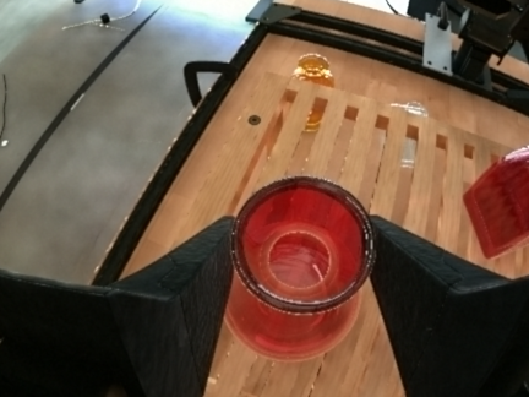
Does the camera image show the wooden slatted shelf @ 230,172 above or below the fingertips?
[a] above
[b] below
[a]
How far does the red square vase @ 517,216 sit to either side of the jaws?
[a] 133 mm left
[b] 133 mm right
[b]
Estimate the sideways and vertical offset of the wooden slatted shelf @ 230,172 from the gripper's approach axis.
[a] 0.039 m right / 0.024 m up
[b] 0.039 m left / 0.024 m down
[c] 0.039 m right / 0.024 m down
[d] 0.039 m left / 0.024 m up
[b]
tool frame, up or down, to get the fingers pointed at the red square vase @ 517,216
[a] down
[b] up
[a]
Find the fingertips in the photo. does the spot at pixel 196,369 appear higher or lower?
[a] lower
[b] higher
[a]
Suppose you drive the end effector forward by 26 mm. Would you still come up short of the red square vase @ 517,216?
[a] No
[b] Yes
[b]
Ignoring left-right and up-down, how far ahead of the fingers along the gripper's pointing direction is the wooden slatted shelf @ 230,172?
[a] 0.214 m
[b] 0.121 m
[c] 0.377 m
[b]
